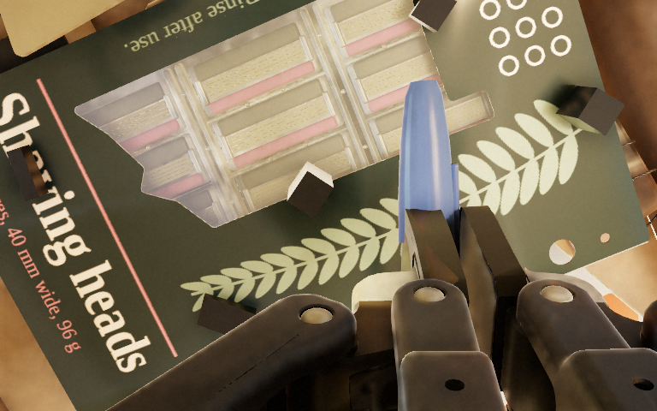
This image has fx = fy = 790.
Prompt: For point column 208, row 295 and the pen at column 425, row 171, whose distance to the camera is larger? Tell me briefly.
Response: Probably point column 208, row 295.

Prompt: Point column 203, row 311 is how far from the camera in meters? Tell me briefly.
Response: Estimated at 0.259 m.

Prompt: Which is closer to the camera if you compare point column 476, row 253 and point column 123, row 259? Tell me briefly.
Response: Point column 476, row 253 is nearer the lens.

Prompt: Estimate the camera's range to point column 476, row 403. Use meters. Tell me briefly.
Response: Looks like 0.091 m.

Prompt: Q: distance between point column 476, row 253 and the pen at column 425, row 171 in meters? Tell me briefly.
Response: Around 0.021 m, point to point.

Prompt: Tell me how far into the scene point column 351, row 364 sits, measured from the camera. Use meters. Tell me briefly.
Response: I'd say 0.117 m.

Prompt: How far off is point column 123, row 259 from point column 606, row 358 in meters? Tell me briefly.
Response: Roughly 0.187 m in a straight line.

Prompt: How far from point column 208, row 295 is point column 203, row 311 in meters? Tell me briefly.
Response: ~0.006 m

